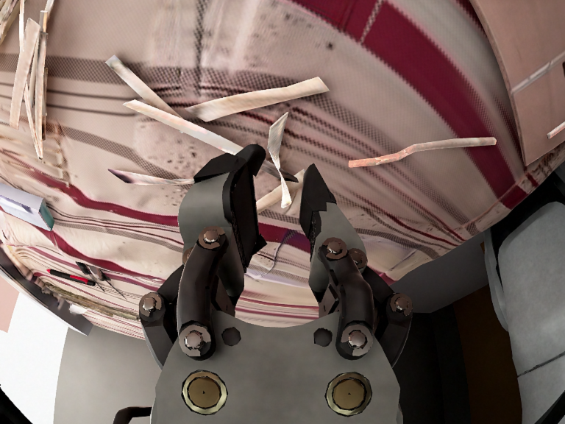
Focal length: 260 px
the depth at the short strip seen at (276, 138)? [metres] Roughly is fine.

approx. 0.15 m

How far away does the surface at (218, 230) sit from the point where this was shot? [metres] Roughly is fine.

approx. 0.08 m

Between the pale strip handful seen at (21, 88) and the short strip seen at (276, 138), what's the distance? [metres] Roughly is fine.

approx. 0.18 m

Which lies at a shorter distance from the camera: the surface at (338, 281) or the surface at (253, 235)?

the surface at (338, 281)

